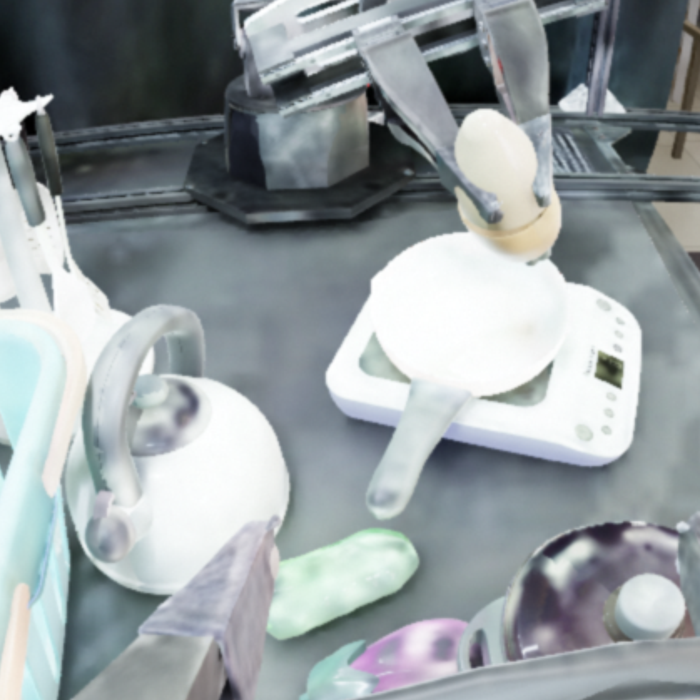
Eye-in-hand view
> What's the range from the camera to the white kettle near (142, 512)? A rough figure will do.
35 cm.
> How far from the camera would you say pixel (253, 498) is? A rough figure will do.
37 cm.
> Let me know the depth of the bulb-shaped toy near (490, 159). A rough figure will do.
25 cm.
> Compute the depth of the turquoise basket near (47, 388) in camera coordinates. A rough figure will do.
30 cm.
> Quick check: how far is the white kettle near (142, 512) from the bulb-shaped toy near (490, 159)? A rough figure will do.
22 cm.
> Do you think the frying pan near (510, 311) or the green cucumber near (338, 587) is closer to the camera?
The green cucumber.
